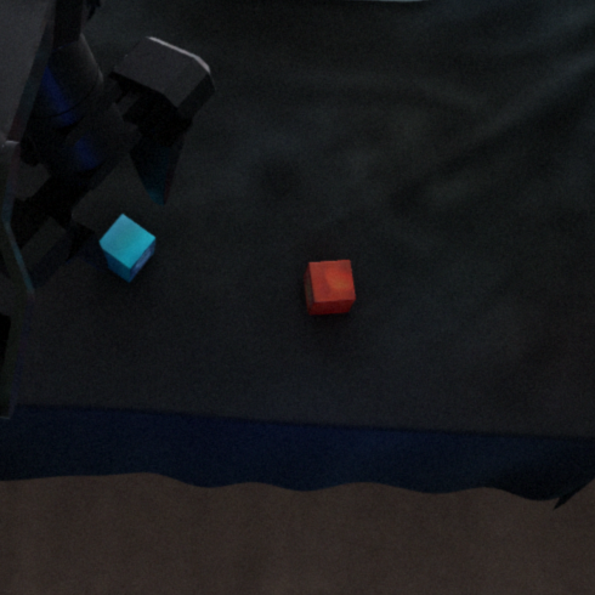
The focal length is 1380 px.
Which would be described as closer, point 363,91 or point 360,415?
point 360,415

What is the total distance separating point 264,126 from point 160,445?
9.93 inches

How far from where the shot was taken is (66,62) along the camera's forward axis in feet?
2.549

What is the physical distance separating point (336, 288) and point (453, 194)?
13.3 cm

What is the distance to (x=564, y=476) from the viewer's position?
3.607ft

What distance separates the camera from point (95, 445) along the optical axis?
1.040 m

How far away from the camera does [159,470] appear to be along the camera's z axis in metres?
1.121

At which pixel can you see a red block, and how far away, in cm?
[323, 290], 97.3 cm

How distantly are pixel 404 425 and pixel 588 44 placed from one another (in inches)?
13.84

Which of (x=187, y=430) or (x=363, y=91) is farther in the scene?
(x=363, y=91)

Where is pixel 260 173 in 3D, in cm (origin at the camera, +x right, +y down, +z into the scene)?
(-2.8, -9.3, 102.8)

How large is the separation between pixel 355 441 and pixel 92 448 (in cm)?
20.2

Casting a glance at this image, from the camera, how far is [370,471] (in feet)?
3.668

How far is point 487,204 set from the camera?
1.046 m

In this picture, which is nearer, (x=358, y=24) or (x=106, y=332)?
(x=106, y=332)

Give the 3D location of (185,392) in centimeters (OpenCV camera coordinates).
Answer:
(-7.9, 6.7, 96.7)

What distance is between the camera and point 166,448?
1.045 m

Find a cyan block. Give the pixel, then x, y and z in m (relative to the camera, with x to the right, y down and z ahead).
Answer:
[128, 244], at (-0.119, -0.037, 0.964)

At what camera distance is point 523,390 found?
1.003 metres
